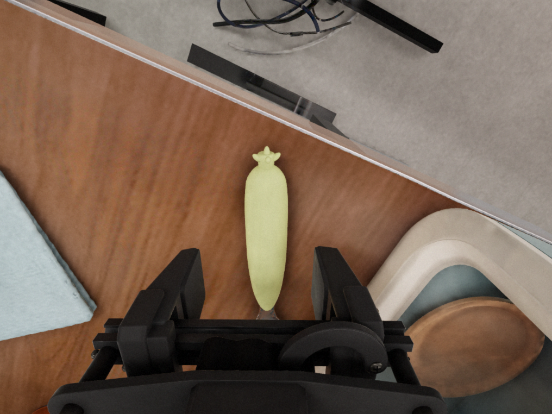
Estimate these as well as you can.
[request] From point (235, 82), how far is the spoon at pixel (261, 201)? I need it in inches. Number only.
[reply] 27.7
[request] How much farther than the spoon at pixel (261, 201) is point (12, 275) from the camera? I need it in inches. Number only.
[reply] 1.0
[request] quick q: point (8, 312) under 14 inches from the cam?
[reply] yep
